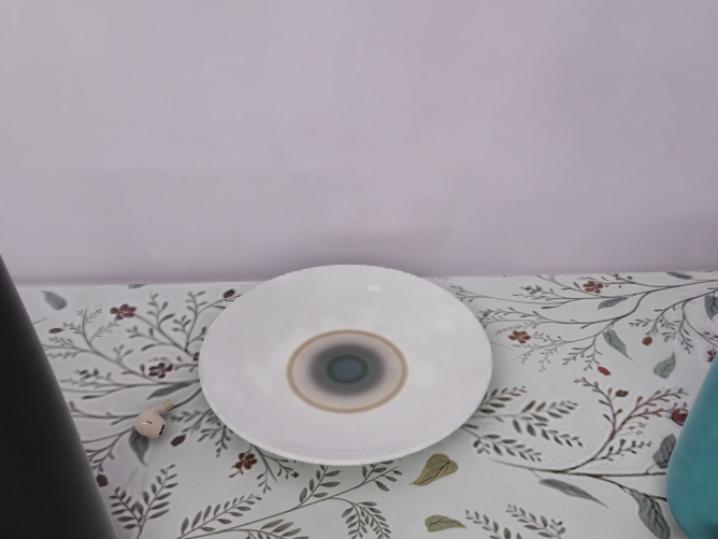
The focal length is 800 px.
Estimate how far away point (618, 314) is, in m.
0.624
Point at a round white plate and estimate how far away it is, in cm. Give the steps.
Location: (304, 397)
Opposite edges: (198, 365), (492, 365)
Apparent size = 492 - 198 = 294 px
Actual size ≈ 19.5 cm
Distance = focal length × actual size / apparent size = 800 × 19.5 / 294 = 53.1 cm
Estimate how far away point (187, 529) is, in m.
0.455
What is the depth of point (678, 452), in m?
0.453
